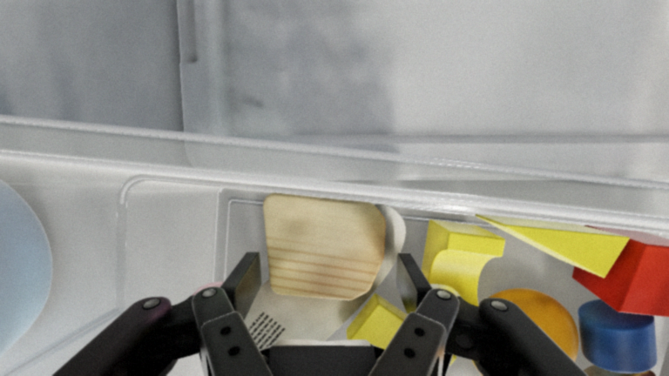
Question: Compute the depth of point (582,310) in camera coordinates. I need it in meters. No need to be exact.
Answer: 0.15 meters

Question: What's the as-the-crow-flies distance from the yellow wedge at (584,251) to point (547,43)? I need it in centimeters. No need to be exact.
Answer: 11 centimeters

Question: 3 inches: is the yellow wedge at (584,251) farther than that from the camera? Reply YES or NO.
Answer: YES

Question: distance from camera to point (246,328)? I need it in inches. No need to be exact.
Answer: 3 inches

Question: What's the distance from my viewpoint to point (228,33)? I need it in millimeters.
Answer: 137 millimeters

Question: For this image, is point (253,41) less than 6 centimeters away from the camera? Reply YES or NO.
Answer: NO

